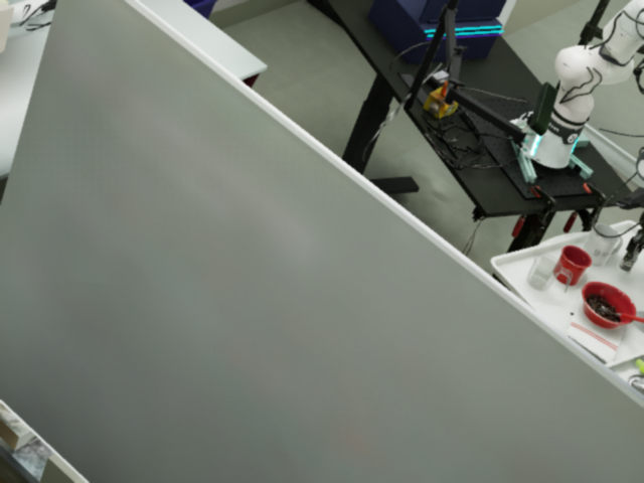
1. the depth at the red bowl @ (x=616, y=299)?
4.40 metres.
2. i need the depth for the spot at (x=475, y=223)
5.83 metres.
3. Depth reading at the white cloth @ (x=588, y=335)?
4.27 metres.
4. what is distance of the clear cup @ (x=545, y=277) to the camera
4.33 metres.
